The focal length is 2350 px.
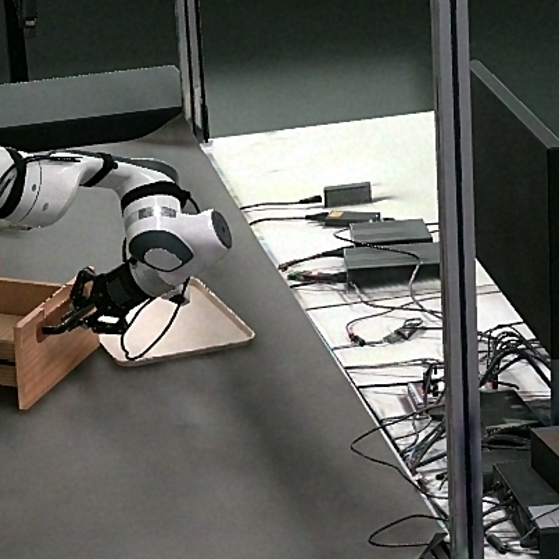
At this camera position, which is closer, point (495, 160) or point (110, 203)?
point (495, 160)

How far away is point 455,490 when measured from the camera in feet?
10.742

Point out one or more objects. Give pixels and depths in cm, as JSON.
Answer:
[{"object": "power adapter", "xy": [355, 194], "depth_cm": 503.4}]

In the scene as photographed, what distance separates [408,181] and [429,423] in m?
1.419

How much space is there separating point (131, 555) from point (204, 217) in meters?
0.657

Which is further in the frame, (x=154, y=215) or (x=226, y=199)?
(x=226, y=199)

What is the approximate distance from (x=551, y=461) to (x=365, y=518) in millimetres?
293

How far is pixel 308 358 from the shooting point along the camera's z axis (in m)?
4.151

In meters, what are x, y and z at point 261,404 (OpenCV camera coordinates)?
(-0.030, 0.211, 3.968)

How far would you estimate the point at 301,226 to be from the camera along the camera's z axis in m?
4.920

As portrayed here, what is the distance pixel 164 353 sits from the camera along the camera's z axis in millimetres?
4211

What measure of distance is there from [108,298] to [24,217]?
1.192 ft

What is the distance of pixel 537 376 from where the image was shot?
4062 millimetres

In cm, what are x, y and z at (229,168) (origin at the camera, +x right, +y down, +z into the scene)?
(-11.4, -25.2, 535.0)

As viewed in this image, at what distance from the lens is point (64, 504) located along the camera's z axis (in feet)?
11.953

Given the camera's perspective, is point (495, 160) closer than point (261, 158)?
Yes

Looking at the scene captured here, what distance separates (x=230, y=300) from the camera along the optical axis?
446.0cm

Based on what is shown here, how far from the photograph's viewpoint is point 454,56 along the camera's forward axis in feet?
10.087
